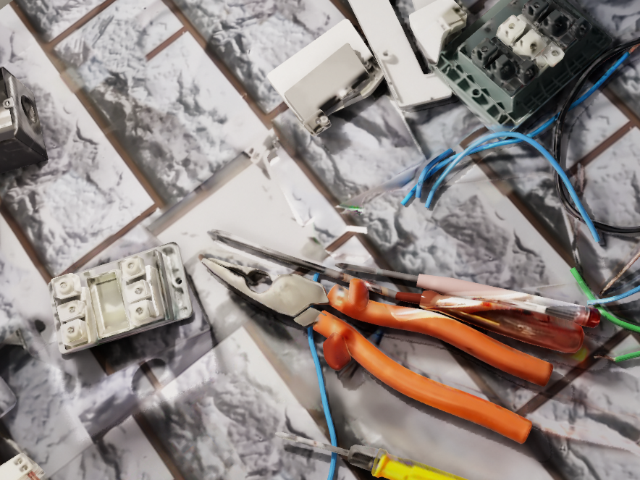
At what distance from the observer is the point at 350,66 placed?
517 millimetres

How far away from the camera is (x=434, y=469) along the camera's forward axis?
0.455m

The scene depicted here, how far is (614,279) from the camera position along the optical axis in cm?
47.7

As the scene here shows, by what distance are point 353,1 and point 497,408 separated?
28.8 cm

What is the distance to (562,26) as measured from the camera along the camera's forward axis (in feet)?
1.600

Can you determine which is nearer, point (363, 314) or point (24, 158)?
point (363, 314)

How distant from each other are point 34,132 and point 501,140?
0.319m

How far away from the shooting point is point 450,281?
0.482m

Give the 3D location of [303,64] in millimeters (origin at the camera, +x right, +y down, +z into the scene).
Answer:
(-11, -120, 534)

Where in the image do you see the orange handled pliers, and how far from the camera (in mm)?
(346, 338), 478 mm

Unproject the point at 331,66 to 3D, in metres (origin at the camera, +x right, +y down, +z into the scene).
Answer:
(0.007, -0.115, 0.520)

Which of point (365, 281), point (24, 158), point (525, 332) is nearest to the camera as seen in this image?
point (525, 332)

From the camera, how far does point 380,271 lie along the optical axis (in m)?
0.493

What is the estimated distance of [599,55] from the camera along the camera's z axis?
51.5 centimetres

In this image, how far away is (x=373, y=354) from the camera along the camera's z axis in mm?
474

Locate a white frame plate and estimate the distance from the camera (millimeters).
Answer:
(410, 87), 519 millimeters

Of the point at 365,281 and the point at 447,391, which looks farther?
the point at 365,281

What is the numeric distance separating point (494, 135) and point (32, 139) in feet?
1.023

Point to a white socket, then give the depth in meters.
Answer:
[118, 290], 0.503 meters

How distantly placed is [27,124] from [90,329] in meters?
0.154
